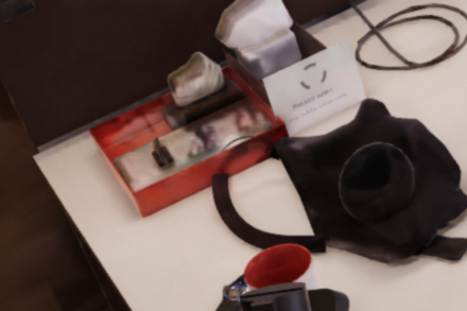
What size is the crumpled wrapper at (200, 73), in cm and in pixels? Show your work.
Real size ≈ 8.6 cm
Endpoints: (170, 88), (219, 65)
Apparent size = √((219 - 170)² + (88 - 65)²) = 54 px
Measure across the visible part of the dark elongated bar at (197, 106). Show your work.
Real size ≈ 12.9 cm
Endpoints: (165, 121), (239, 88)
Apparent size = √((239 - 165)² + (121 - 88)²) = 81 px
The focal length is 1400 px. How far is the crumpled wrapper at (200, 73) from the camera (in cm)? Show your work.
Depth = focal length · real size / apparent size = 1400 · 8.6 / 54 = 223.0 cm
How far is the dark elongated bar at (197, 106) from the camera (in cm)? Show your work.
Depth = focal length · real size / apparent size = 1400 · 12.9 / 81 = 223.0 cm
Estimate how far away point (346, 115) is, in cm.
215.3
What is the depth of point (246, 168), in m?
2.097
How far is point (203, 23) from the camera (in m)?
2.326
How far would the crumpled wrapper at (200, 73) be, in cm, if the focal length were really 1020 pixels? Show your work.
Depth = focal length · real size / apparent size = 1020 · 8.6 / 54 = 162.4 cm
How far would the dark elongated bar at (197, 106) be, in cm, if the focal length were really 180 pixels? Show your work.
Depth = focal length · real size / apparent size = 180 · 12.9 / 81 = 28.7 cm
